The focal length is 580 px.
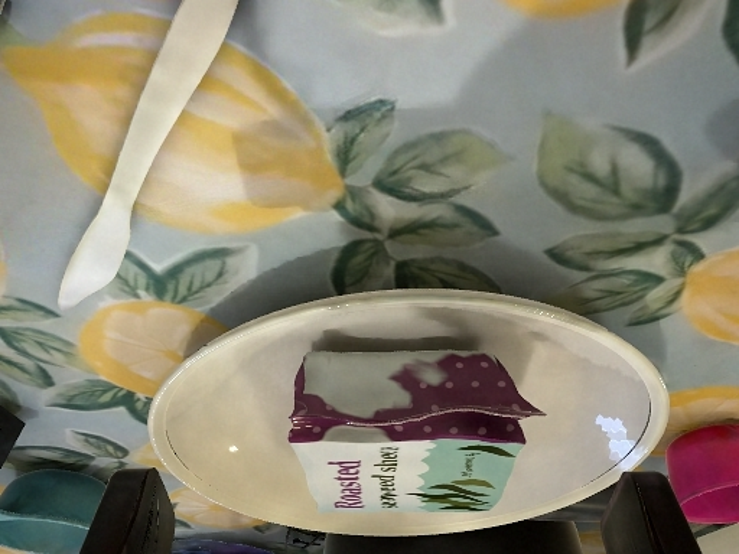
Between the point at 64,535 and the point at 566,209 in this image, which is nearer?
the point at 566,209

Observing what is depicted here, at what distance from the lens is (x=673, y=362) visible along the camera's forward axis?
260 mm

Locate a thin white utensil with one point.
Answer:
(110,222)

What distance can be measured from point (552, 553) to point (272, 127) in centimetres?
30.4

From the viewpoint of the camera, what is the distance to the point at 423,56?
150 mm

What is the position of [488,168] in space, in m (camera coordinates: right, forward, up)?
(0.036, 0.177, 0.033)

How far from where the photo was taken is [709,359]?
259 millimetres

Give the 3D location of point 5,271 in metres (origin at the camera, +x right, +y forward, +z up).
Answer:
(-0.131, 0.211, 0.002)

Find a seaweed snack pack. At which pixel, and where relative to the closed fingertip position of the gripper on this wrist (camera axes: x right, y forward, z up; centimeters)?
(416, 414), offset (1.3, 8.5, -1.6)

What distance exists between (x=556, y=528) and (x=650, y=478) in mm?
291

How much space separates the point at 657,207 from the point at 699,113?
3.5 cm

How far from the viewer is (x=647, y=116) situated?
163 millimetres

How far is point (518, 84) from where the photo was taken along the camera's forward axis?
0.156 meters

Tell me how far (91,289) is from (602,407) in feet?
0.711

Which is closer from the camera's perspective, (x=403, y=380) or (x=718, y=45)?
(x=718, y=45)

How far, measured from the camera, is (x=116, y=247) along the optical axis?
0.652ft

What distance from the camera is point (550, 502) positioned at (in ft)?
1.016

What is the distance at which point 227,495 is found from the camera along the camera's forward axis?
0.300 meters

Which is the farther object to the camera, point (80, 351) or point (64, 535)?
point (64, 535)
